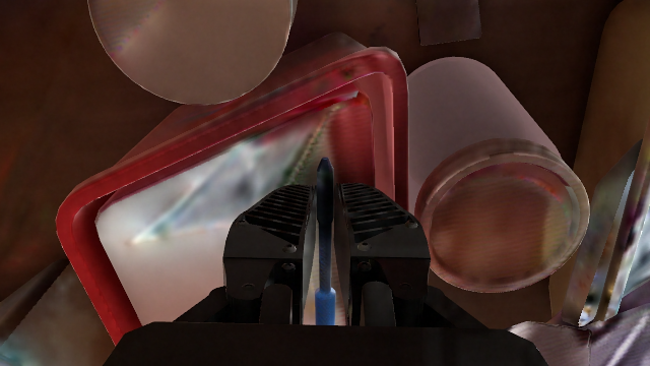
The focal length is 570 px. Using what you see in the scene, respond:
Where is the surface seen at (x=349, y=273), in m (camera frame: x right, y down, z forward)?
(0.007, 0.025, 0.159)

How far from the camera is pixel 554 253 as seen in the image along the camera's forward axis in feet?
0.748

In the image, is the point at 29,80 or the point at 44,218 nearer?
the point at 29,80

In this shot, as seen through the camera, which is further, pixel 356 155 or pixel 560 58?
pixel 560 58

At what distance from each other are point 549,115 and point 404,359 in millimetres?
258

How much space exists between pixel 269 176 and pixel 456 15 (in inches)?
5.51

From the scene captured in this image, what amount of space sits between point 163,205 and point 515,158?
0.134m

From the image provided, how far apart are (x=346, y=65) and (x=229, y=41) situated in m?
0.039

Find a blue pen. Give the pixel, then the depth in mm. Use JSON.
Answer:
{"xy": [327, 209], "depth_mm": 213}

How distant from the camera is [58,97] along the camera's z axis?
315 mm

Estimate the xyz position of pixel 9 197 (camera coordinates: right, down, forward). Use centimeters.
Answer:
(-19.1, 0.9, 34.7)

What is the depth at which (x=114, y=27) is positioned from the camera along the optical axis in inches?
7.06

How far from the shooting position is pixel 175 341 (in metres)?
0.102

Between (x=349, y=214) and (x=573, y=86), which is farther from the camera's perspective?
(x=573, y=86)

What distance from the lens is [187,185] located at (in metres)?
0.221

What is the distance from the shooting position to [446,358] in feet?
0.326

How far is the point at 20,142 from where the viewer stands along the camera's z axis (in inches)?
12.93

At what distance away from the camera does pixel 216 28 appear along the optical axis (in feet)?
0.589
